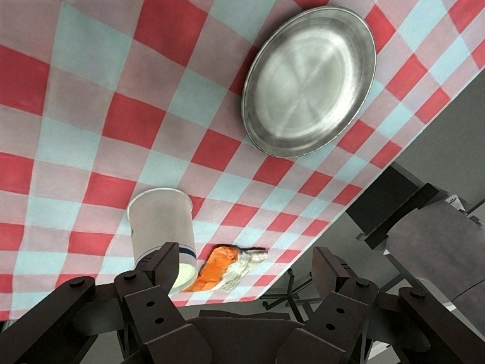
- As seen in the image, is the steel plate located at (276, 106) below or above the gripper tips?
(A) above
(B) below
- (A)
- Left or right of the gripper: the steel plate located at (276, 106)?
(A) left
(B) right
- (B)
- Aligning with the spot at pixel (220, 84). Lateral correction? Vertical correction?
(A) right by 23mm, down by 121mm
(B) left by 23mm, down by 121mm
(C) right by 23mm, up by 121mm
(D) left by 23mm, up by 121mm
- (D)
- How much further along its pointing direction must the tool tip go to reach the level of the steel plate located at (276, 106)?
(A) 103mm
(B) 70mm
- (A)
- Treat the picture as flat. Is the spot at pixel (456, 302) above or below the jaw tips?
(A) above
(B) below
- (B)
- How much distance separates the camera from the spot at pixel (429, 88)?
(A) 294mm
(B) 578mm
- (A)
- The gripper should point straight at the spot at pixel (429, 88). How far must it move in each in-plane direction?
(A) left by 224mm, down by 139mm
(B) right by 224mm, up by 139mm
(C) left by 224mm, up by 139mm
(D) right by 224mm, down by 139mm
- (B)
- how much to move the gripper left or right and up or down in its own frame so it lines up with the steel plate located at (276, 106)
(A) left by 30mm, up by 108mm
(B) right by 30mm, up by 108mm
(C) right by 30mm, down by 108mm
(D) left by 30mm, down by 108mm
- (B)
